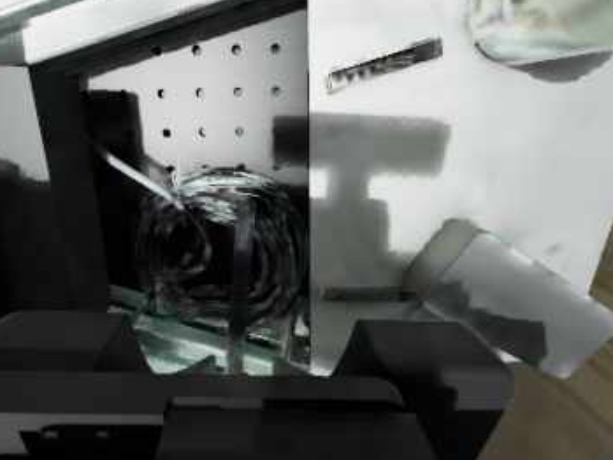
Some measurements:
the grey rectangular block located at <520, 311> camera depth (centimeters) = 19.5
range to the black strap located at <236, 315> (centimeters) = 20.1
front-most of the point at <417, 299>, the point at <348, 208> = point at <348, 208>
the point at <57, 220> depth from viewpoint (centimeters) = 11.8
